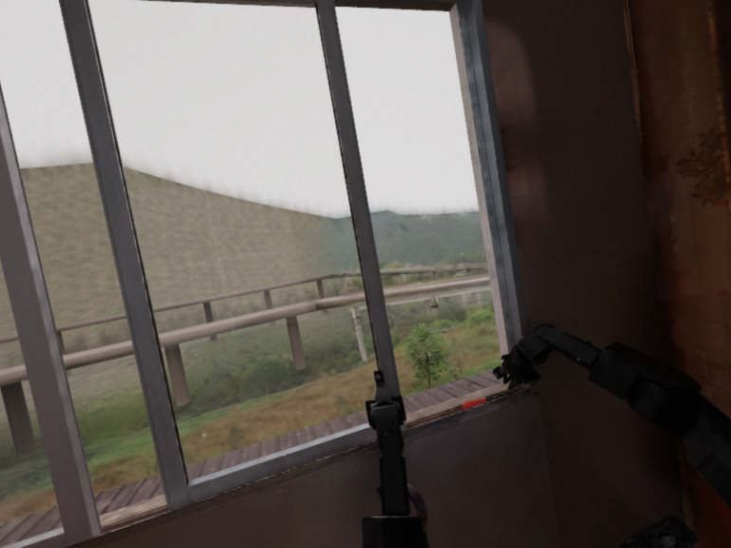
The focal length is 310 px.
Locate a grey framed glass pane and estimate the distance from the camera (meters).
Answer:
(46, 348), 0.646 meters

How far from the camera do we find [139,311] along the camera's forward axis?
0.734 m

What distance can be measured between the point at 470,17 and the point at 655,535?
1.304 metres

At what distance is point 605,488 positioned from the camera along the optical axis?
1170 millimetres

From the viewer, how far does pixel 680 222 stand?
114.8 centimetres

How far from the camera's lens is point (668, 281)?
1210 millimetres

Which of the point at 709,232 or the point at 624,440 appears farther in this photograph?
the point at 624,440

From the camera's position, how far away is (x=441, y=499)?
957 millimetres

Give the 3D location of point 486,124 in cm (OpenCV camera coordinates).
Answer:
(38.7, -48.7, 104.3)

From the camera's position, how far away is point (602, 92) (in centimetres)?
115.4

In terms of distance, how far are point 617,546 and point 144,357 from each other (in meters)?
1.709

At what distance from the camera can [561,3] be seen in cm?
109.4

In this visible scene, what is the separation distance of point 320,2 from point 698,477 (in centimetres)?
207.2

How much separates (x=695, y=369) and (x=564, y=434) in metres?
0.542

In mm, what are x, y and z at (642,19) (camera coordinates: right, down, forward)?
(948, -877, 1137)

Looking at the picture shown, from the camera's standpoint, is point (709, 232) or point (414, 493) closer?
point (414, 493)

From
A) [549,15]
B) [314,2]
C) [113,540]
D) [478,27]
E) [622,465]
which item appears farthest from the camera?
[622,465]

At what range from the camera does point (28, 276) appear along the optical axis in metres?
0.636
